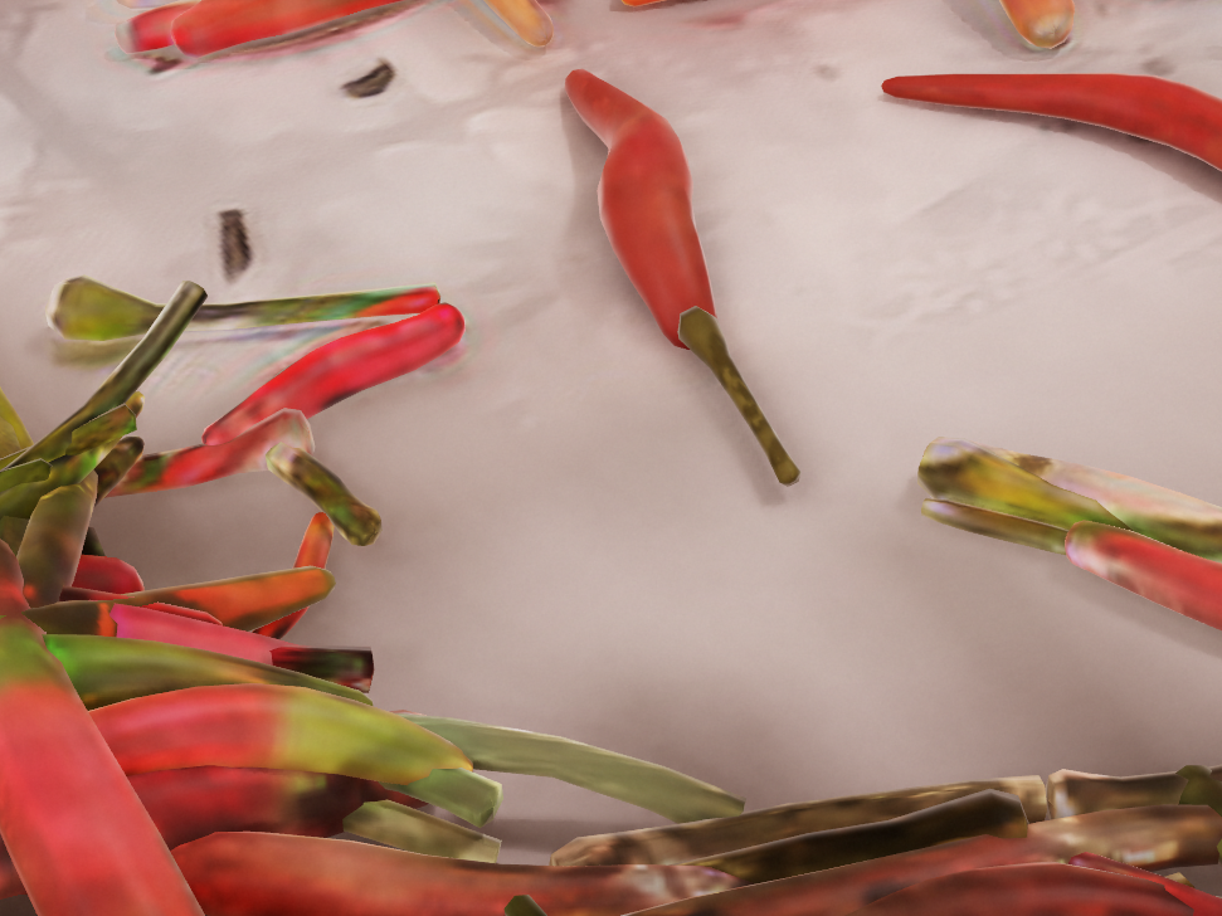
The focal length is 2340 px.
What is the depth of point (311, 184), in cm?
32.0
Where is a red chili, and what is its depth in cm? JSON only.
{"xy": [658, 209], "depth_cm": 28.7}
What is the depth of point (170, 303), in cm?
25.5
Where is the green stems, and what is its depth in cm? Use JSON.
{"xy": [1132, 529], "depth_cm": 24.6}
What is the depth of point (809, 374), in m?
0.278
